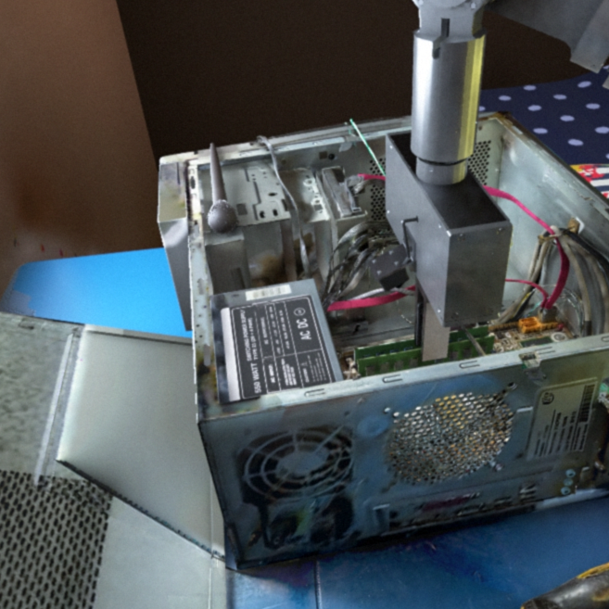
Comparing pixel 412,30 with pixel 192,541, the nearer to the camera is pixel 192,541.
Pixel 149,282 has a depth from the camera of 32 inches.
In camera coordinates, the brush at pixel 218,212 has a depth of 22 inches.
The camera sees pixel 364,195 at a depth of 29 inches.
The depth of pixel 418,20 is 80 inches.
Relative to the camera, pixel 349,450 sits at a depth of 17 inches.
